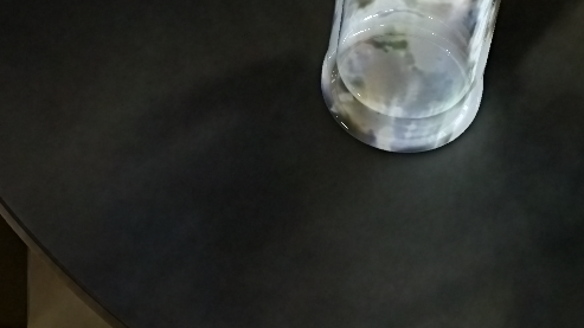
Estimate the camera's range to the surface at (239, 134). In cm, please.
109.3 cm
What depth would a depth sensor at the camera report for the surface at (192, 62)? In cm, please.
112.1 cm
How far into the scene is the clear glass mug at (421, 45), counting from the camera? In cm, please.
100.8 cm
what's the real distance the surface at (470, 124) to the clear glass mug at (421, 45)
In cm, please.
11.4 cm
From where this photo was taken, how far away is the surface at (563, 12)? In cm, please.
116.1 cm
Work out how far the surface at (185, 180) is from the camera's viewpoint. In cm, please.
107.3 cm
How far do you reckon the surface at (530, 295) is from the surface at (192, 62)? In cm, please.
24.9 cm
